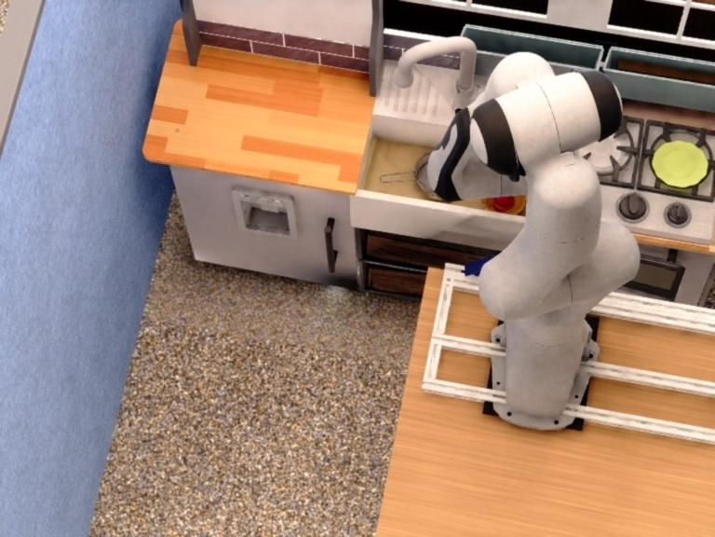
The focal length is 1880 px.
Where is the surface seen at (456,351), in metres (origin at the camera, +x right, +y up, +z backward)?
(0.170, -0.143, -3.237)

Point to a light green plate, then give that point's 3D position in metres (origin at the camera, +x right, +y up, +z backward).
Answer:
[690, 167], at (0.585, 0.178, -3.311)

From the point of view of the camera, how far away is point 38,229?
290.4 centimetres

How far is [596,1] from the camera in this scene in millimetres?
3124

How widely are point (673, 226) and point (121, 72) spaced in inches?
39.36

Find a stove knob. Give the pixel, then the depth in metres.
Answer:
(627, 206), 3.301 metres

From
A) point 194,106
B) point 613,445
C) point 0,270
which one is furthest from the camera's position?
point 194,106

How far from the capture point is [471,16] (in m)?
3.539

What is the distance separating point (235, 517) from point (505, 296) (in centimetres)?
104.0

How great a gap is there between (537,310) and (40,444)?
0.875 m

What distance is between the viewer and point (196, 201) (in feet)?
11.626

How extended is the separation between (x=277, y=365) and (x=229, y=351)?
0.338 feet

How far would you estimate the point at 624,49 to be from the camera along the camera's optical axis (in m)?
3.258

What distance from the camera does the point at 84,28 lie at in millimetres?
2973

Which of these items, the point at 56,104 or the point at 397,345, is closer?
the point at 56,104

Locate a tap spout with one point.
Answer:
(407, 74)

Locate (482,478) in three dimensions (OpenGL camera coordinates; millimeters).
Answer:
(210, -351, -3153)

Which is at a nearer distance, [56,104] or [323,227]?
[56,104]

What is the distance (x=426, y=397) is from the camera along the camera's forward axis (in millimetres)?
3208

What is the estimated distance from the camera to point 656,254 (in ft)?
11.101
